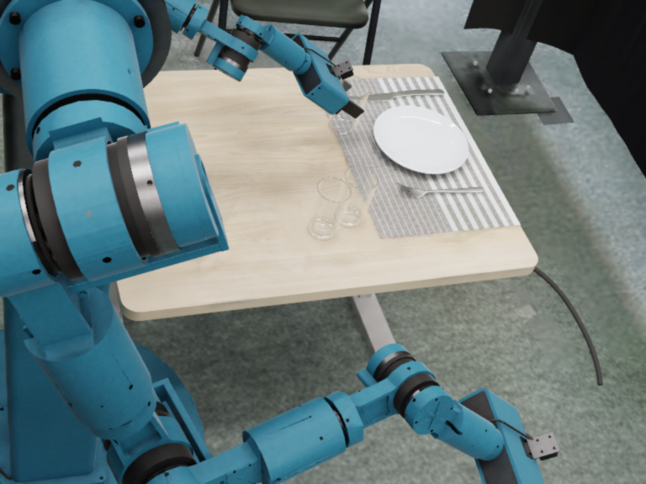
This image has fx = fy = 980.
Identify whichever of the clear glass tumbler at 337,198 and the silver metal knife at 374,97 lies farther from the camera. silver metal knife
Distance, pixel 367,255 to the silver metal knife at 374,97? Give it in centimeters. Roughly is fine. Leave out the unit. 45
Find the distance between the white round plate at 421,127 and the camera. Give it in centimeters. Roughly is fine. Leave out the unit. 205
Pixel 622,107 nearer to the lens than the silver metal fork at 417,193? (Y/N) N
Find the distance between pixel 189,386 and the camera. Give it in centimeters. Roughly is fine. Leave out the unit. 223
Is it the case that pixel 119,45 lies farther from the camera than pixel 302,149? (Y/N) N
